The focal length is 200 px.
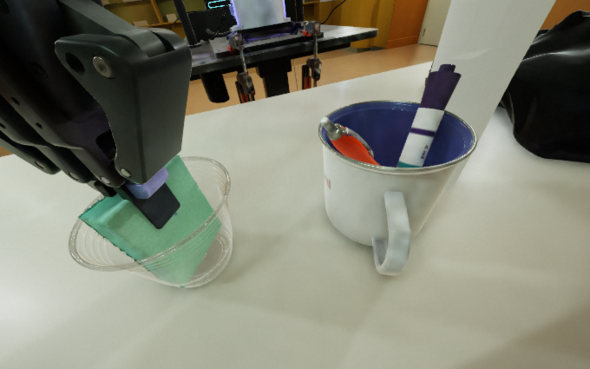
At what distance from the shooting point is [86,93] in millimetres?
74

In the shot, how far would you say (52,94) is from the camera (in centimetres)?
6.8

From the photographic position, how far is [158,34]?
0.209 ft

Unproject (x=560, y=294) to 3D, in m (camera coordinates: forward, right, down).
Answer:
(0.138, 0.171, 0.071)

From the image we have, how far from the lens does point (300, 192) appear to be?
0.230 metres

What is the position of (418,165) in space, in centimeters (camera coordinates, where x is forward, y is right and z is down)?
(15.4, 9.2, -1.5)

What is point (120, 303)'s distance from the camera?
0.158 meters

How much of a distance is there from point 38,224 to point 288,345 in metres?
0.318

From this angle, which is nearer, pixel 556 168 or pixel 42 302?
pixel 42 302

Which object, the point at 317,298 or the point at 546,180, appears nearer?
the point at 317,298

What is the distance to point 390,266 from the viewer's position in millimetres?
115

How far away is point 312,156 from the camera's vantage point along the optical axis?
0.915ft

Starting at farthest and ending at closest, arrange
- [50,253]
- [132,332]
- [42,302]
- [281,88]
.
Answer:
[281,88]
[50,253]
[42,302]
[132,332]

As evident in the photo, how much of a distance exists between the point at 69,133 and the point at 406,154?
188 millimetres

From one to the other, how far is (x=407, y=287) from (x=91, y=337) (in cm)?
22.6

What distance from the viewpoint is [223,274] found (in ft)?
0.550

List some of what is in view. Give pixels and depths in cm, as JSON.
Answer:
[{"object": "marker", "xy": [426, 121], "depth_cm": 14.4}]

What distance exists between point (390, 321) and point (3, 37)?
0.212 m
